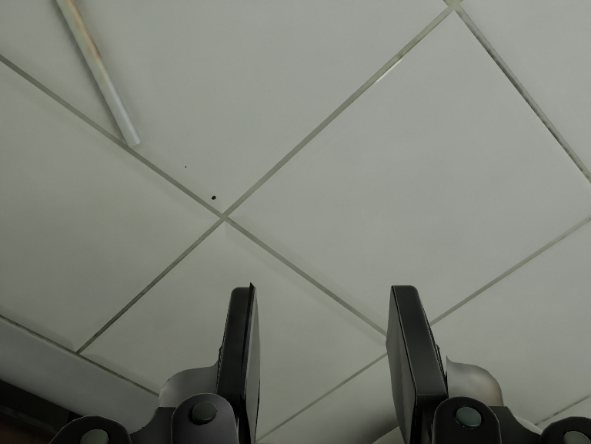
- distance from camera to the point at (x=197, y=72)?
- ~7.3 in.
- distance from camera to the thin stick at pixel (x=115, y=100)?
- ~7.3 in.
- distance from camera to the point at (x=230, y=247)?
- ~9.1 in.
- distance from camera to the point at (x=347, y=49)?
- ~7.3 in.
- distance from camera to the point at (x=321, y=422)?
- ~11.9 in.
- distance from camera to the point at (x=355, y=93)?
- ~7.7 in.
